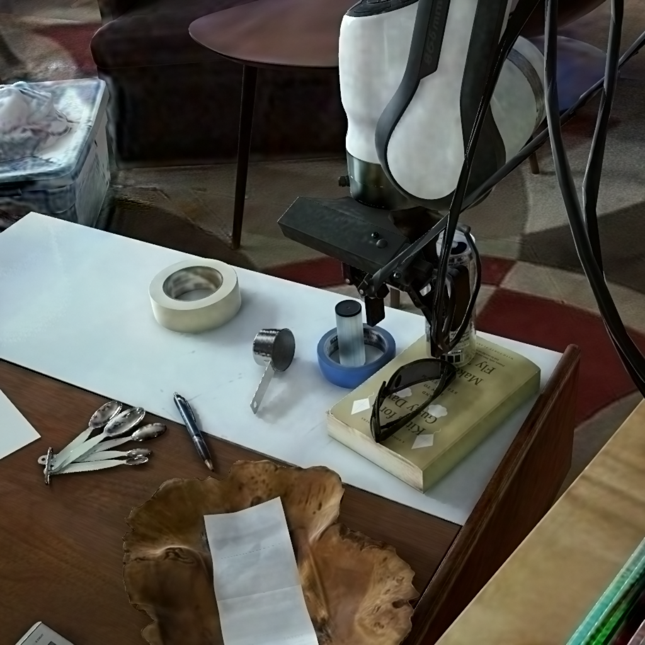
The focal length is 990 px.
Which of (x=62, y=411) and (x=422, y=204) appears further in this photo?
(x=62, y=411)

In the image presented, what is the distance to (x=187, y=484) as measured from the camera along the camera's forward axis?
3.222 feet

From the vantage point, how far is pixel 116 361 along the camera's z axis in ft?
4.025

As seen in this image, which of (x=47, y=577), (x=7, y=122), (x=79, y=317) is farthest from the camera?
(x=7, y=122)

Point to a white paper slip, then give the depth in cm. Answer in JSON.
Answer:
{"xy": [233, 575], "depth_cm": 91.9}

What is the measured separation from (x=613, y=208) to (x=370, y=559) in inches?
57.93

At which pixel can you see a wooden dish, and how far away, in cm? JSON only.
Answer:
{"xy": [165, 582], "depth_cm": 90.4}

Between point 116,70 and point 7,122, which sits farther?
point 116,70

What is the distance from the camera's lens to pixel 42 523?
1.024 metres

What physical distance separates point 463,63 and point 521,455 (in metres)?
0.485

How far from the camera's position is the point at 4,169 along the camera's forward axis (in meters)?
2.051

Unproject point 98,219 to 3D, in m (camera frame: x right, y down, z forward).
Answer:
(-0.530, -0.244, 2.331)

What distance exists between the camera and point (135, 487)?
1.055 meters

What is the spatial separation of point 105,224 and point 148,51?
410mm

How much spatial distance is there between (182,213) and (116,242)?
0.871 meters

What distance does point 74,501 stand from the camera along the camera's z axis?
1046 mm

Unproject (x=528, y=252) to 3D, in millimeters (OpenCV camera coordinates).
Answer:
(429, -145, 2050)

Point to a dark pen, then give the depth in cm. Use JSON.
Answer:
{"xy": [200, 449], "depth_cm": 107.7}

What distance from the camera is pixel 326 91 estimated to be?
235.4cm

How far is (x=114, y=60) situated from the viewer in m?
2.277
